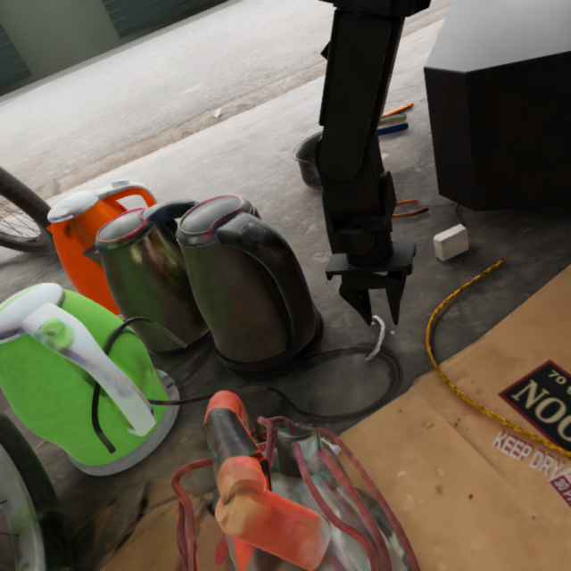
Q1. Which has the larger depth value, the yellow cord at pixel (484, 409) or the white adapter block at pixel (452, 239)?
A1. the white adapter block

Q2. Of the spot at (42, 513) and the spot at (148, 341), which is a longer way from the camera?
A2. the spot at (148, 341)

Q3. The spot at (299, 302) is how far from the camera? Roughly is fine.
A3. 0.50 m

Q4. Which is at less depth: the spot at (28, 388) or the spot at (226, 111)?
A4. the spot at (28, 388)

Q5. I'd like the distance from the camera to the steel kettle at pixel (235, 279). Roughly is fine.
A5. 0.54 m

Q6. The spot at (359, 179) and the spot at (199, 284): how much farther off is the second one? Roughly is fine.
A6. 0.08 m

